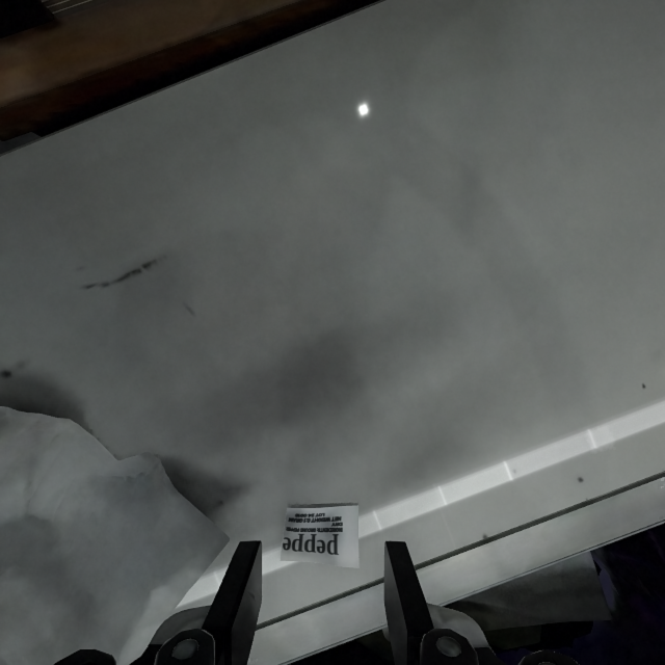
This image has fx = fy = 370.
Which way should you move, and how far in each direction, so you point directly at pixel [276, 255]? No need to be exact. Reply in plain English.
The horizontal and vertical correction to target pixel [276, 255] is 2 cm to the left and 11 cm up.

Relative to my fingertips, how far to the side is pixel [65, 179]? No need to be exact. Reply in plain English.
To line the gripper up with pixel [65, 179], it needs to move 10 cm to the left.

If I'm looking through this camera, how far away is the small white packet? No need to be exact. Reply in plain English.
Judging by eye, the small white packet is 14 cm from the camera.

How far forward is pixel [363, 553], measured from the fingertips along where the gripper points? No need to be exact. Reply in plain English.
In the pointing direction, the distance still to close between the jaws and pixel [363, 553] is 2 cm.

